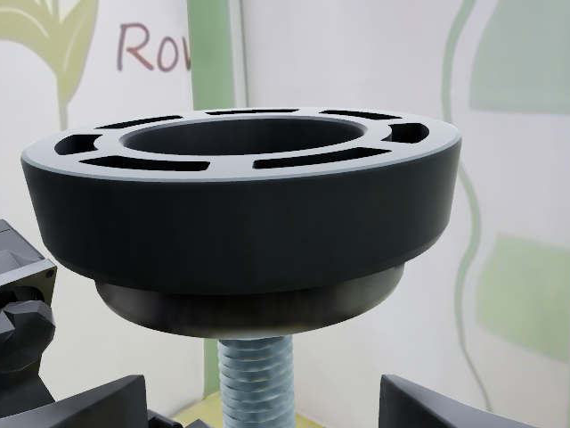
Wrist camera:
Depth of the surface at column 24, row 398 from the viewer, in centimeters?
around 16.5 centimeters
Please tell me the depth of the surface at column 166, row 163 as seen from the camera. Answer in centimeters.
around 7.1 centimeters
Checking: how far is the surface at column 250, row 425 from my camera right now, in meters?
around 0.096 meters
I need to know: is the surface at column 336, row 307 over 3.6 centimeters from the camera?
yep
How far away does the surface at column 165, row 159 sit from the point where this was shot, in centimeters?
around 7.2 centimeters
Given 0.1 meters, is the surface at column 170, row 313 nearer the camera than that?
yep
